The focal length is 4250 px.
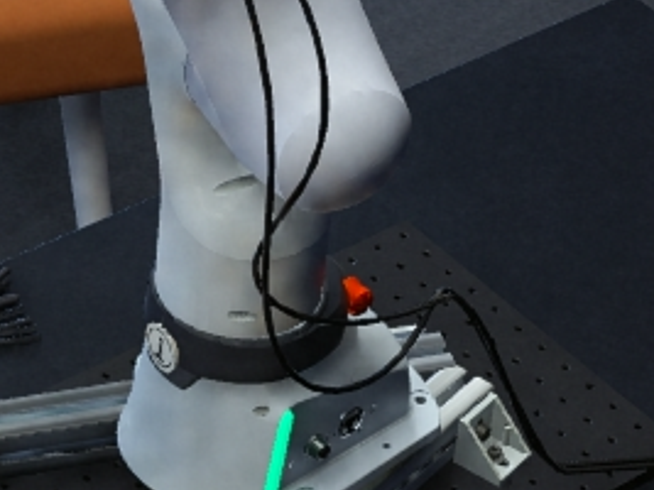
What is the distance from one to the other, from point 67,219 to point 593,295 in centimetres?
124.9

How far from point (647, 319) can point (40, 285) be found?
446 mm

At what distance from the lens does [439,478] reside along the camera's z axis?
294.9cm

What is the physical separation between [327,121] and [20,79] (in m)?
1.46

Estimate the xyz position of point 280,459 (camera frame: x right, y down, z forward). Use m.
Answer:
(-0.030, 0.141, 2.791)

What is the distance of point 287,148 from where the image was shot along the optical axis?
2560 mm

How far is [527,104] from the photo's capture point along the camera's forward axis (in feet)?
10.86

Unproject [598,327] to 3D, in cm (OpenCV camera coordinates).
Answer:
(19.9, 6.0, 311.0)

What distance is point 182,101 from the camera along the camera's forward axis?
2679mm

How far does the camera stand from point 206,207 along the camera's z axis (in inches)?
106.11

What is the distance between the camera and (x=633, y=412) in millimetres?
3022

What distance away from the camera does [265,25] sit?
8.357 ft

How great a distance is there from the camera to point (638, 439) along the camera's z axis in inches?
118.12

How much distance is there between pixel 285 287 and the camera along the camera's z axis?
8.930 feet

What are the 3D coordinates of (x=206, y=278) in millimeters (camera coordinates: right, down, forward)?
(-76, 21, 2714)
